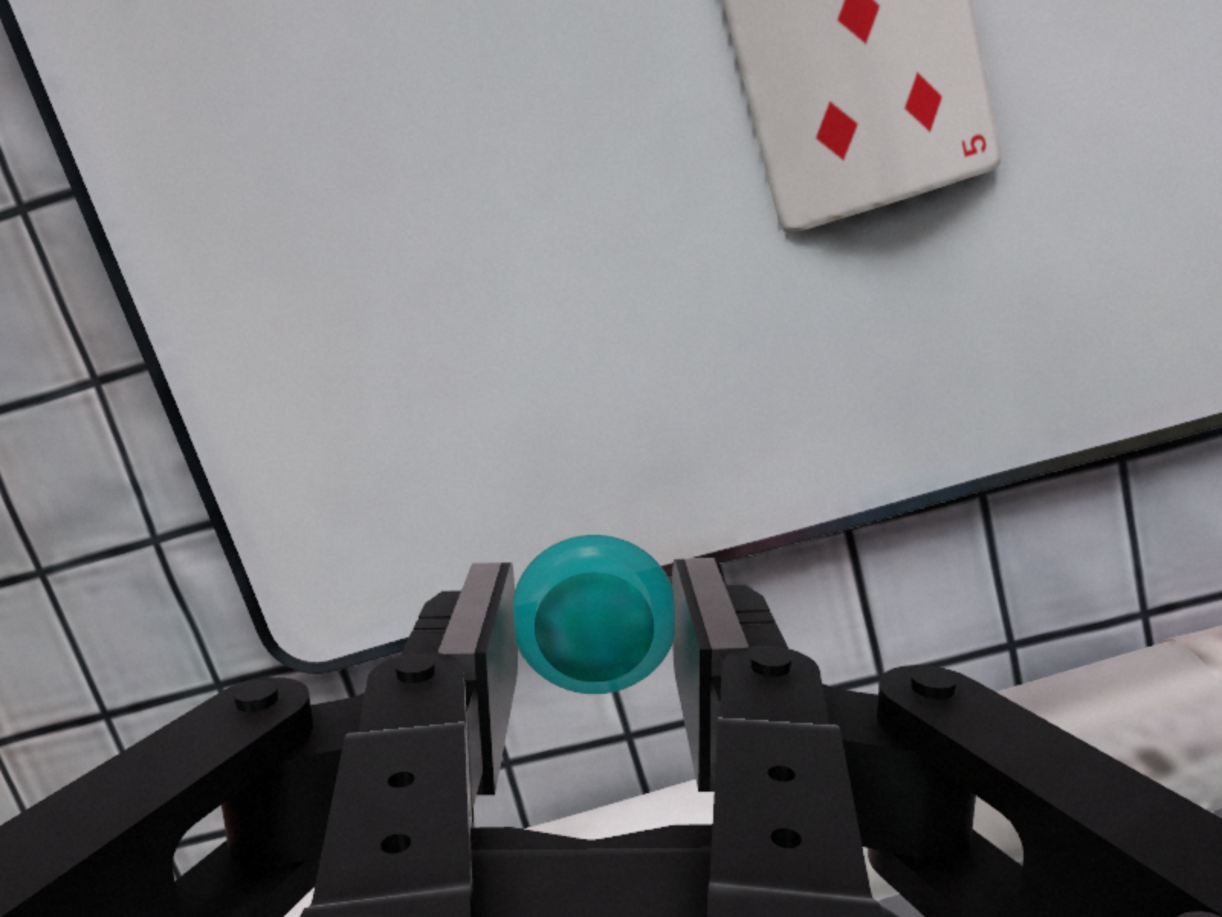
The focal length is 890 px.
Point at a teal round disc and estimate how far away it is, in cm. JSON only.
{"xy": [623, 616], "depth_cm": 15.0}
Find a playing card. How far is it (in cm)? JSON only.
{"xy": [883, 77], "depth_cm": 20.9}
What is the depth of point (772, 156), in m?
0.219
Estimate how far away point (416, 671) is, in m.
0.110
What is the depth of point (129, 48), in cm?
21.8
